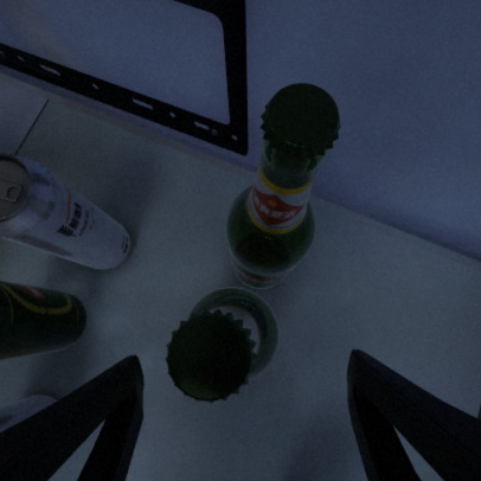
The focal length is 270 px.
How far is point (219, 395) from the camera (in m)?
0.083
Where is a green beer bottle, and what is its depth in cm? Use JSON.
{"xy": [30, 315], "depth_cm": 24.8}
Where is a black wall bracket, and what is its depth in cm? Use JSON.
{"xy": [68, 81], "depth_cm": 39.7}
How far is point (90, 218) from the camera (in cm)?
25.9
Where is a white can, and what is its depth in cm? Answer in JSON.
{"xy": [68, 222], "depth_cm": 23.0}
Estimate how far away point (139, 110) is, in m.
0.393
